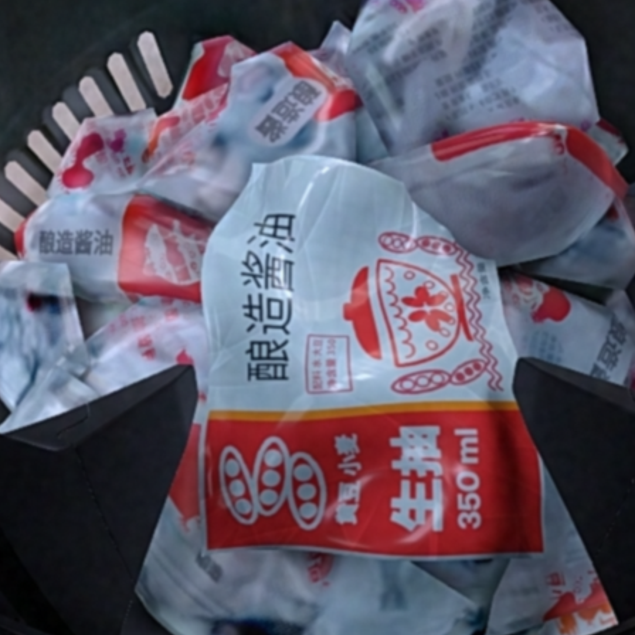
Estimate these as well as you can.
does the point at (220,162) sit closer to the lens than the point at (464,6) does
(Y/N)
N
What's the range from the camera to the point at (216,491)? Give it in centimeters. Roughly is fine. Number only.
13
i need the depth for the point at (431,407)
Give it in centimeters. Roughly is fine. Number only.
11
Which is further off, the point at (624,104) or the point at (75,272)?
point at (75,272)
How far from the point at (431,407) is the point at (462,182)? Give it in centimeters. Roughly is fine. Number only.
7
